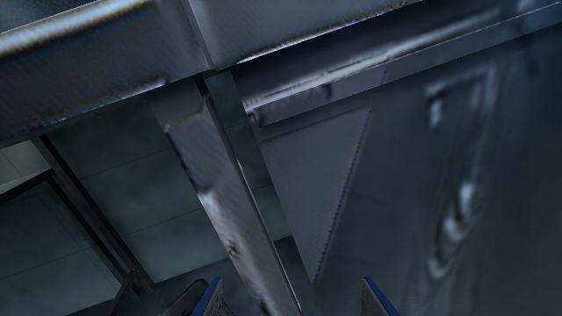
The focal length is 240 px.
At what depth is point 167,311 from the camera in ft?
2.27

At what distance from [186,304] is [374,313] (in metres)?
0.76

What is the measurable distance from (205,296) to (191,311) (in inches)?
28.21

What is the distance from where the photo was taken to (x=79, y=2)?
16.7cm

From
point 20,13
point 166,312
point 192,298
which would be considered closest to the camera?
point 20,13

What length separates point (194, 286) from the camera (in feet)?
2.44

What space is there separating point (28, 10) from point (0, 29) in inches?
0.80

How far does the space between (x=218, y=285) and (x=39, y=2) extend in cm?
21.0

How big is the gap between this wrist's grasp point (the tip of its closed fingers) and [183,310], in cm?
73.0

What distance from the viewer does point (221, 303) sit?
15.0 cm

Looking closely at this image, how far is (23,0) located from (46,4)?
10mm

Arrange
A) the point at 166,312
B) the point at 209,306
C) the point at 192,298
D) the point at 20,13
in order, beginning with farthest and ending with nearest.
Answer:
the point at 192,298, the point at 166,312, the point at 20,13, the point at 209,306

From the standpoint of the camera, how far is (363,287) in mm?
152

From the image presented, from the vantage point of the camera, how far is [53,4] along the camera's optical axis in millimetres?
159

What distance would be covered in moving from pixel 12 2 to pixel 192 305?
31.18 inches

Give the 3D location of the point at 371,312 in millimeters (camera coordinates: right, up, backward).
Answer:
(51, -87, -137)

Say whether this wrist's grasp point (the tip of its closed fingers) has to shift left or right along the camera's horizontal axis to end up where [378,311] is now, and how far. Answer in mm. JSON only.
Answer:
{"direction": "right", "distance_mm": 44}

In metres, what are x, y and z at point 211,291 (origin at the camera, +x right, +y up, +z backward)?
(-0.040, -0.077, -0.139)

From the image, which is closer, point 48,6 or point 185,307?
point 48,6

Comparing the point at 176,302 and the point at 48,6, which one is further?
the point at 176,302

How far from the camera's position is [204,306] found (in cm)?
12.6

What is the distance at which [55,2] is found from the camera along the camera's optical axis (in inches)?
6.26

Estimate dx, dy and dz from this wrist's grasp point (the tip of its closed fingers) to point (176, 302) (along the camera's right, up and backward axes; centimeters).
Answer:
(-31.1, -33.2, -55.4)

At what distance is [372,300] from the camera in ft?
0.45

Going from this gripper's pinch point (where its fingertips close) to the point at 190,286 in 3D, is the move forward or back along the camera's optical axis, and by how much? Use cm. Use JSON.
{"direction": "forward", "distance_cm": 58.7}

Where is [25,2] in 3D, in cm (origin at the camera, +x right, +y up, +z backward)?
(-15.8, 9.7, -15.1)

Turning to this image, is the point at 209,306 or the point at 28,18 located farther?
the point at 28,18
